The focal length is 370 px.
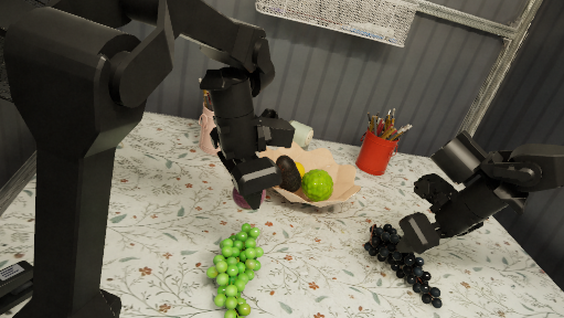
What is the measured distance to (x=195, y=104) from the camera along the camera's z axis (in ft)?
3.694

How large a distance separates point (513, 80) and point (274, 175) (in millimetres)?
965

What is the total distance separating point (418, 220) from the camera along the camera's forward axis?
58.4 cm

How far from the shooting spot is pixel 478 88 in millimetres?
1191

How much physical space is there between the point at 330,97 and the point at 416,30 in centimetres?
31.5

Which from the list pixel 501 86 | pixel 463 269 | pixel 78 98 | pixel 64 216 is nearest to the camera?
pixel 78 98

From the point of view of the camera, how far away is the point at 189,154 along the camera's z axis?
0.932 m

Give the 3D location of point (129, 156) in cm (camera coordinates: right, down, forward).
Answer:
(-34.5, -0.6, 86.6)

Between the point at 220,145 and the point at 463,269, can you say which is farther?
the point at 463,269

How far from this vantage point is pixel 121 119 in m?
0.263

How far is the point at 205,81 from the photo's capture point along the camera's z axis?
48.2cm

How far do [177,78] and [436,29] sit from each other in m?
0.767

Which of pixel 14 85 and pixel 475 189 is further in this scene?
pixel 475 189

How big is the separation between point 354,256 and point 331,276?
0.277ft

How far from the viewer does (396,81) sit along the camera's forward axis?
1151 millimetres

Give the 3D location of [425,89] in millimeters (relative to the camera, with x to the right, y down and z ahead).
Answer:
(462, -222, 1176)

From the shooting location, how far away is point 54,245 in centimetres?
29.4
